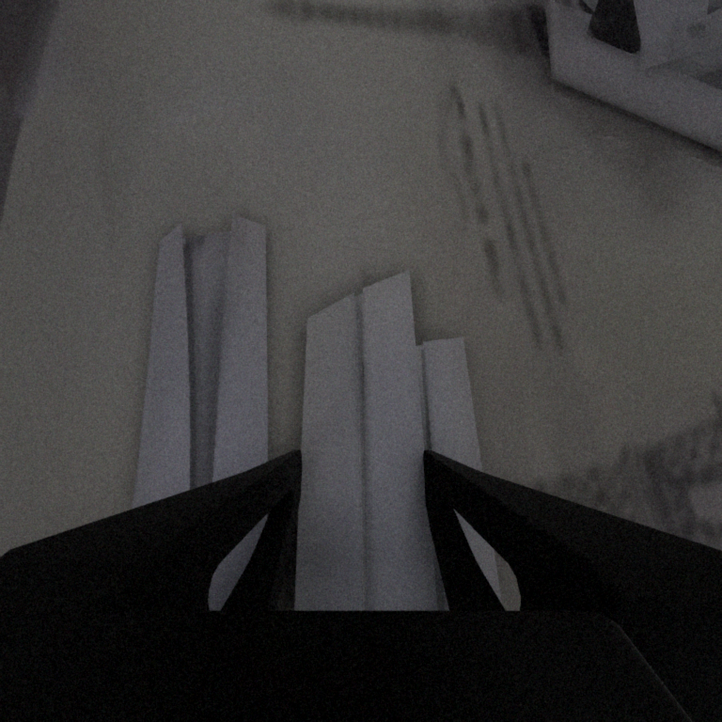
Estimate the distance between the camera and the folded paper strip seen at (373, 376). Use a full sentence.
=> Judging by eye, the folded paper strip seen at (373, 376) is 11.3 cm from the camera.
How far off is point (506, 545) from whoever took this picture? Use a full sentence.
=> Point (506, 545) is at a depth of 5.0 cm.
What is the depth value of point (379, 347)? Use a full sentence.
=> The range from the camera to point (379, 347) is 11.6 cm.
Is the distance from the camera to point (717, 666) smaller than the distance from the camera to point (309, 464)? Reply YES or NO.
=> YES
